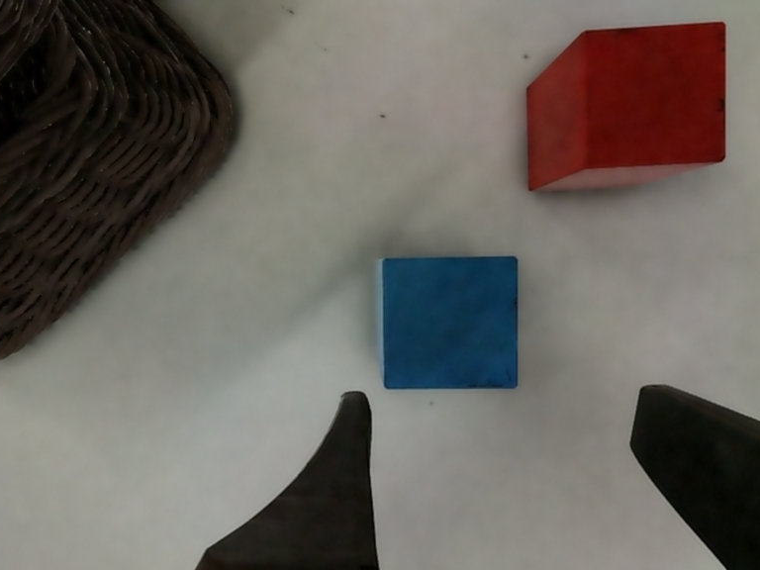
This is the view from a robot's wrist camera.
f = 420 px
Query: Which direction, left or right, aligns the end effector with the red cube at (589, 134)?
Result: right
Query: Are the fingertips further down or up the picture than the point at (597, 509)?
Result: up
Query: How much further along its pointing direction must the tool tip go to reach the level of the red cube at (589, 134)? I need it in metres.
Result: around 0.059 metres
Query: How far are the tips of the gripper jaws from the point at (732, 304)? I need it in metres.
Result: around 0.167 metres
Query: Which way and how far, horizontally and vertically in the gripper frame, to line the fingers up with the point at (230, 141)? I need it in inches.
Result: 3.9 inches to the left / 3.0 inches up
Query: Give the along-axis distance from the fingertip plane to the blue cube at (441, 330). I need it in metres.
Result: around 0.041 metres
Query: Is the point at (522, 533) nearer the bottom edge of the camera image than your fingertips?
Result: yes
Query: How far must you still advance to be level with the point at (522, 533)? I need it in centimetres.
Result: around 6.2 centimetres
